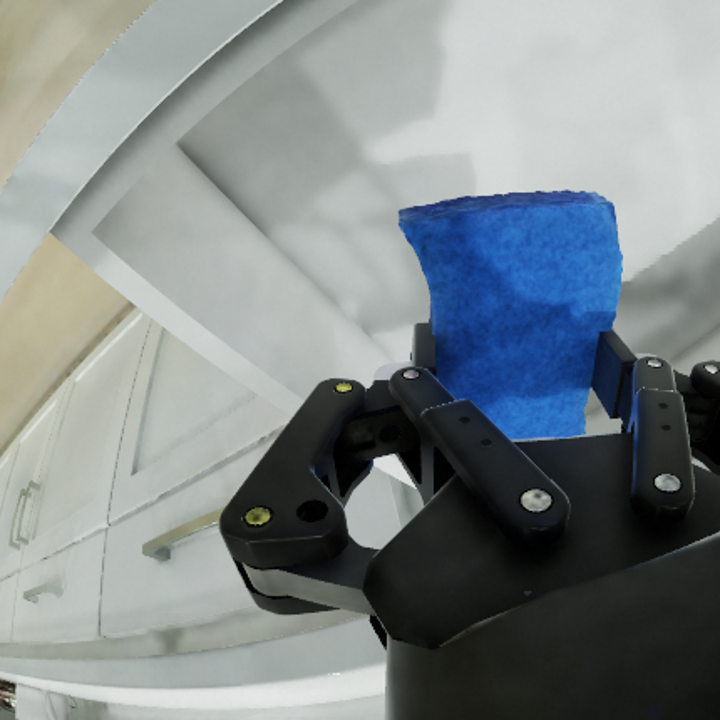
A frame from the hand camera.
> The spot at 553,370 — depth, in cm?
14.8 cm
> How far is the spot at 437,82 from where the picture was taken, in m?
0.200 m
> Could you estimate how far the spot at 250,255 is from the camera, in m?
0.226 m
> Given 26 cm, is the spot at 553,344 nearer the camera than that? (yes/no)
yes
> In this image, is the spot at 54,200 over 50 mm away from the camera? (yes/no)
yes
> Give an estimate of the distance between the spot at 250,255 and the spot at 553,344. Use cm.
15.7 cm
